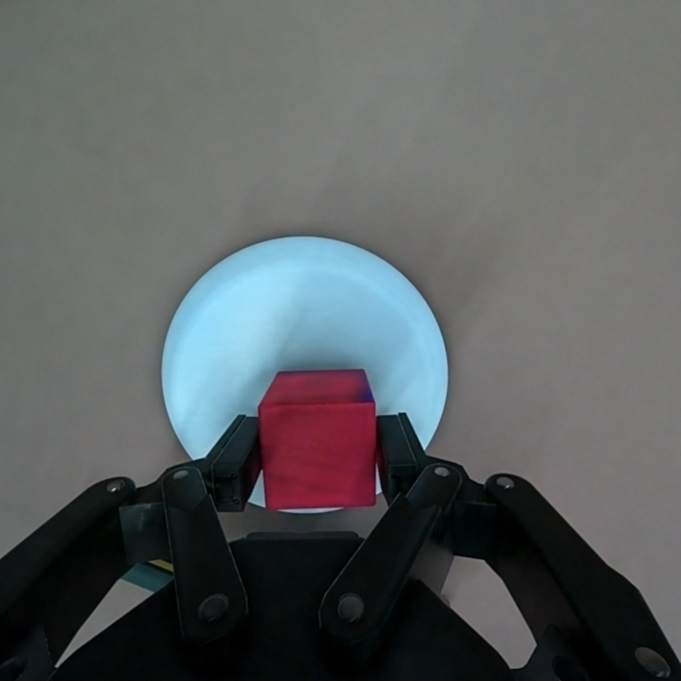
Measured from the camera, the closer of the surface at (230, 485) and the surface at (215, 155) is the surface at (230, 485).
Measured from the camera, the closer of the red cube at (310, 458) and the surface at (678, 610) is the red cube at (310, 458).
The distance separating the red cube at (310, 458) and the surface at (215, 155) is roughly 7 inches.
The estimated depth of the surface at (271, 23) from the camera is 7 inches.
